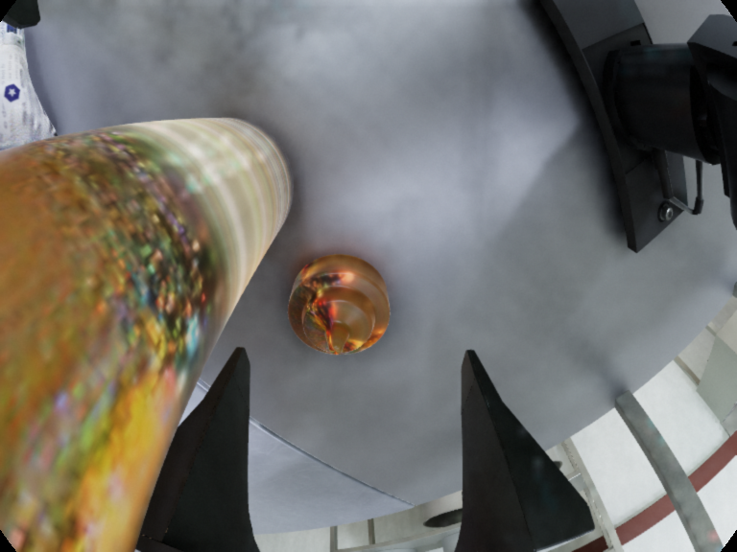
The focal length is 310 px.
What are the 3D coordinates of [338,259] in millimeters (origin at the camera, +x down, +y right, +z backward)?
(-9, -16, -165)

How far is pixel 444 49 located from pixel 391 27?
0.094 ft

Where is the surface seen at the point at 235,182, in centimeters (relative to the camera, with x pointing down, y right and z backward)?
(-2.5, -3.5, -7.4)

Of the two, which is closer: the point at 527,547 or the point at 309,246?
the point at 527,547

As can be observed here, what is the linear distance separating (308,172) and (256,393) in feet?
0.57

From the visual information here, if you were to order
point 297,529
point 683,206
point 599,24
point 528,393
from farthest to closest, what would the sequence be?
point 297,529 → point 528,393 → point 683,206 → point 599,24

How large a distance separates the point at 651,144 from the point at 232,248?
205 millimetres

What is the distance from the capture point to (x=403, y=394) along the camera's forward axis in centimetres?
22.9

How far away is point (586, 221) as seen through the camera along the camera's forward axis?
0.17 m

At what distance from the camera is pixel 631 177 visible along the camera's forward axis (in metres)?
0.14

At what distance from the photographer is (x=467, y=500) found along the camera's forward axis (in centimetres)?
9.6

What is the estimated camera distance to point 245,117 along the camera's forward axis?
0.13m

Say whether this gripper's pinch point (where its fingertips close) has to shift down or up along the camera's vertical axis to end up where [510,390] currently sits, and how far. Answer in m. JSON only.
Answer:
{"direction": "down", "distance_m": 0.061}

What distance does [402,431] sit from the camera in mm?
256

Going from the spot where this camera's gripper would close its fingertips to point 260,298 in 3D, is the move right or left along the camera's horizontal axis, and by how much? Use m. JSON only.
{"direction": "left", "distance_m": 0.061}

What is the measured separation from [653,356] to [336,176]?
1.327ft

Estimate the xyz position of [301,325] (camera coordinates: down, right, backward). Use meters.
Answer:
(0.027, -0.037, -0.166)

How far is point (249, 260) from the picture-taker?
82mm

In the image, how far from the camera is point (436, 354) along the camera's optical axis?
8.28 inches

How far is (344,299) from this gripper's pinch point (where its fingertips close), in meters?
0.04

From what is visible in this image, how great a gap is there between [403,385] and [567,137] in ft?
0.67

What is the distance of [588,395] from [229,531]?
1.149 ft

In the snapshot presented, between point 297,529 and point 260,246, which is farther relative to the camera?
point 297,529

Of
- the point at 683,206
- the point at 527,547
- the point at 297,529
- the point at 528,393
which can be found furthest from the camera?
the point at 297,529

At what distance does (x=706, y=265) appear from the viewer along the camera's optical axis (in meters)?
0.19

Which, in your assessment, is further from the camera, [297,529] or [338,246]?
[297,529]

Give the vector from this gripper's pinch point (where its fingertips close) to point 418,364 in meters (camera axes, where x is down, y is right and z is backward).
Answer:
(0.024, 0.042, -0.094)
